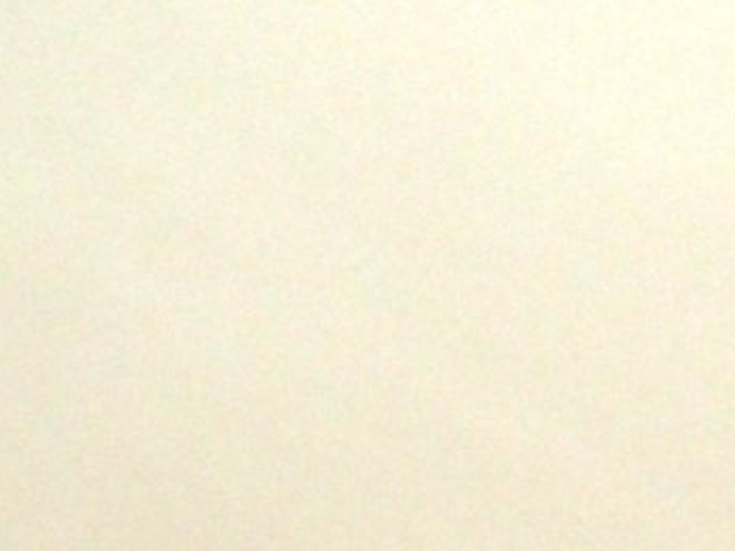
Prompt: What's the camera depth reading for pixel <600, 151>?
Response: approximately 310 millimetres

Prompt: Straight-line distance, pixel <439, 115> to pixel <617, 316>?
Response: approximately 51 millimetres

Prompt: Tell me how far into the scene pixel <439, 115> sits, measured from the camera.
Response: approximately 307 millimetres

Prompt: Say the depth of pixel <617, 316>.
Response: approximately 277 millimetres

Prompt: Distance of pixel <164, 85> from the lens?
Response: approximately 296 millimetres

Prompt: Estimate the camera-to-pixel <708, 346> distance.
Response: approximately 276 millimetres

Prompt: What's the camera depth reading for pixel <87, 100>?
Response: approximately 288 millimetres

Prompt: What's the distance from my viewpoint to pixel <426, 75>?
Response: approximately 316 millimetres

